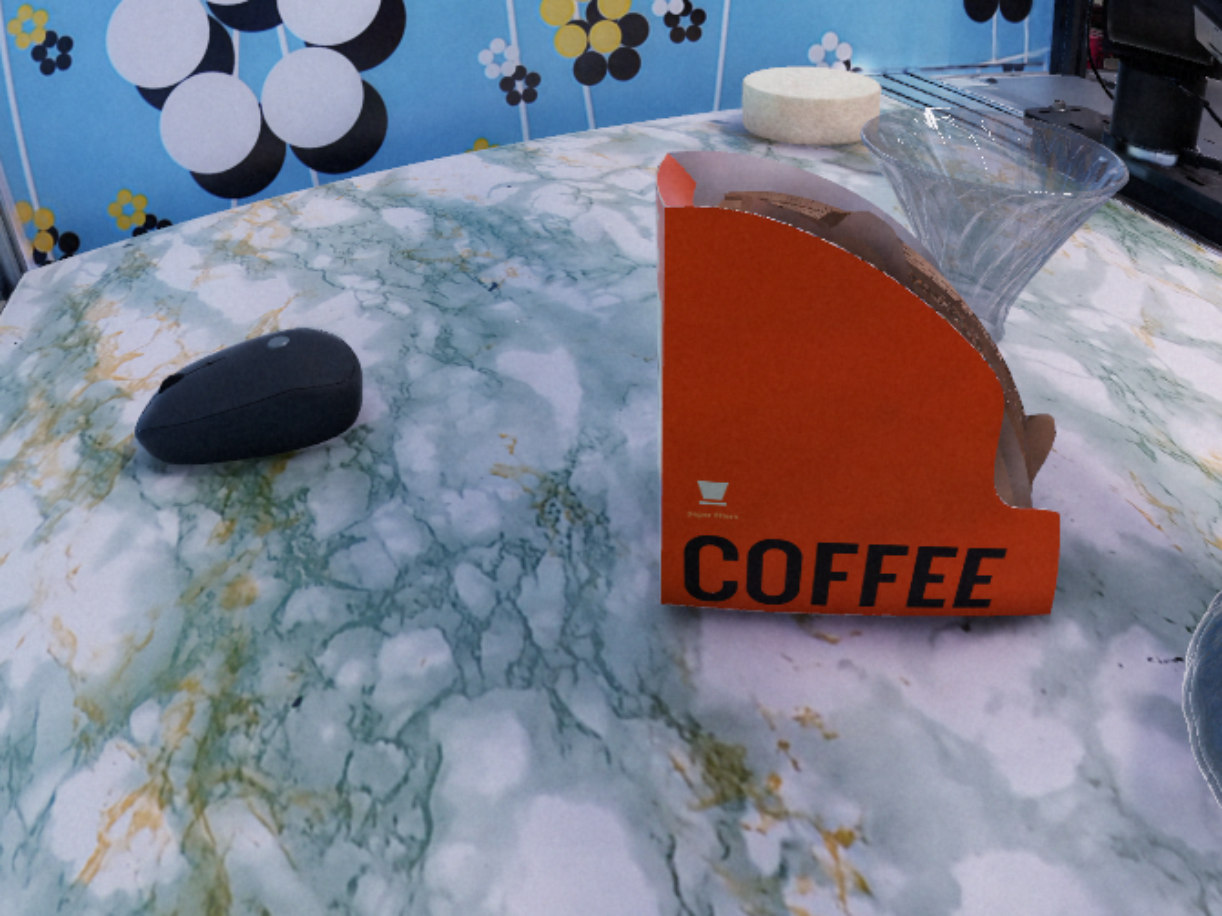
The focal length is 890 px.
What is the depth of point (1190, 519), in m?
0.271
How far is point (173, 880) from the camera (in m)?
0.180
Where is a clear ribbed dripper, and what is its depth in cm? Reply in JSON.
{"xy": [995, 162], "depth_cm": 36.2}
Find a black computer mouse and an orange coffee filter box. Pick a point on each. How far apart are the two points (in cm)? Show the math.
Black computer mouse: at (186, 419), depth ≈ 30.1 cm
Orange coffee filter box: at (816, 350), depth ≈ 19.9 cm
Gap in the image plane ≈ 21.4 cm
Depth gap = 30.1 - 19.9 = 10.2 cm
Distance = √(gap in the image plane² + depth gap²) = √(21.4² + 10.2²) = 23.7 cm
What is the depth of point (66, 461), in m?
0.324
